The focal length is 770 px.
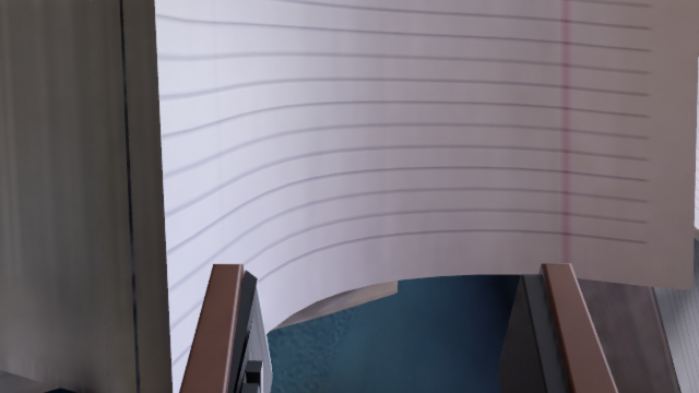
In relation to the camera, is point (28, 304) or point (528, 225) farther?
point (528, 225)

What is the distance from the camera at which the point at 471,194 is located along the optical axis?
0.943 feet

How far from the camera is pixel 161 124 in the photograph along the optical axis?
0.16m

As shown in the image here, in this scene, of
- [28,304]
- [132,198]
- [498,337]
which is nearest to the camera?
[132,198]

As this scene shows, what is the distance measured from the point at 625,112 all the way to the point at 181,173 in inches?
7.23

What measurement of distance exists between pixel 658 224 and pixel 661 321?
41.1cm

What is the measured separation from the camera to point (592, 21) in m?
0.28

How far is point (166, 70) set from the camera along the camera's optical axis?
0.16 m

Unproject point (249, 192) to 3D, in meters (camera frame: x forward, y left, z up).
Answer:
(0.214, 0.028, 0.001)

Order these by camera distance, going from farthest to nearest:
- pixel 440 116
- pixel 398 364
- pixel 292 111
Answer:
pixel 398 364, pixel 440 116, pixel 292 111

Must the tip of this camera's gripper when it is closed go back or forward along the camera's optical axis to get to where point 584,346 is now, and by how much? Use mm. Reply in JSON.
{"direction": "back", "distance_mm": 19}

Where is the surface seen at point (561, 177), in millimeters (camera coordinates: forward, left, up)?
(291, -80, 7)

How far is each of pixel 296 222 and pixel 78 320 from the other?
8.0 cm

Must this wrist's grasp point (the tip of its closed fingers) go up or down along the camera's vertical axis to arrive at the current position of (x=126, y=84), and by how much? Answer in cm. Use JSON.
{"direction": "up", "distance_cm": 4.4}

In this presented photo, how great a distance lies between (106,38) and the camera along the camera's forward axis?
16.6 centimetres

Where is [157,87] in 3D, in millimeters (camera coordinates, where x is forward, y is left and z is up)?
(157, 39, 22)

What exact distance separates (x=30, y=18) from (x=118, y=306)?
0.232 feet

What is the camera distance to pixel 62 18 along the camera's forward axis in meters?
0.17

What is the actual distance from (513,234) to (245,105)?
130 mm

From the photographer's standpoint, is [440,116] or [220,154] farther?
[440,116]

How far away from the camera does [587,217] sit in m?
0.29

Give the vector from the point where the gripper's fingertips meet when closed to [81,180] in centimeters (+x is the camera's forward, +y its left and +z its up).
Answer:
(5.8, 6.8, 2.3)

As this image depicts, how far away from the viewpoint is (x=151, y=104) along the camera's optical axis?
0.520 ft

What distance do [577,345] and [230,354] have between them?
45 millimetres

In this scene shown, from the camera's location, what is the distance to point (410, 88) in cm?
27.4

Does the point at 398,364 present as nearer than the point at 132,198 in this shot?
No

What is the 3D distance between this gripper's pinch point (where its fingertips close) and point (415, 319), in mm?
472
